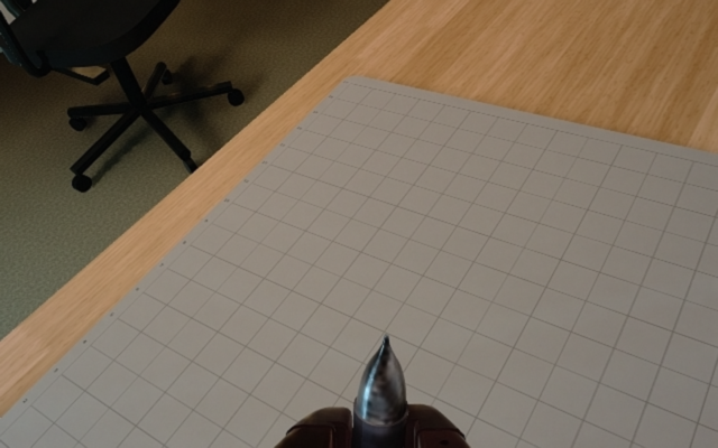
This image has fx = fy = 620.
Measured in 3D, the distance from the point at (707, 355) to the point at (629, 48) is 325 mm.
The real-world distance between the point at (57, 57) and the point at (193, 441) is approximately 1622 mm.
From where the picture was taken, the point at (629, 48) is about 570 mm away.
The point at (57, 57) appears at a camera distance of 1699 mm.
Comparing how far the point at (669, 35) and the point at (707, 355) are from the camera, the nearer is the point at (707, 355).
